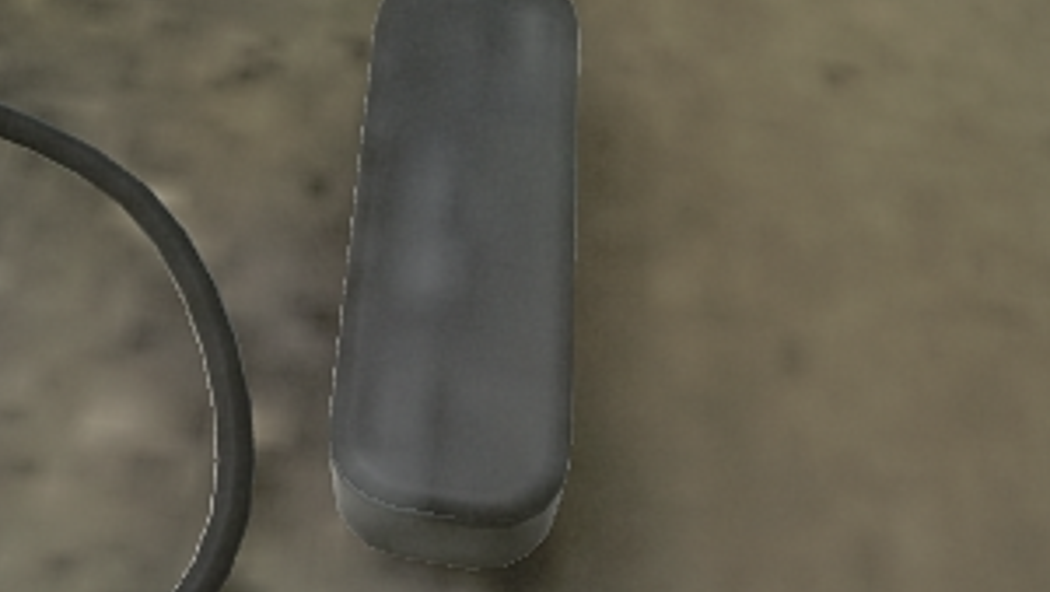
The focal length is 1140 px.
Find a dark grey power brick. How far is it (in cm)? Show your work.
Position in the image: (432, 201)
Edges: (347, 265), (573, 269)
Apparent size = √((573 − 347)² + (269 − 265)²) = 226 px
Physical size ≈ 3.5 cm
Depth = focal length × physical size / apparent size = 1140 × 3.5 / 226 = 17.7 cm
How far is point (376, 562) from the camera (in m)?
0.180
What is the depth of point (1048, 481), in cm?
20.9
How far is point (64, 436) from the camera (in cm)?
17.9
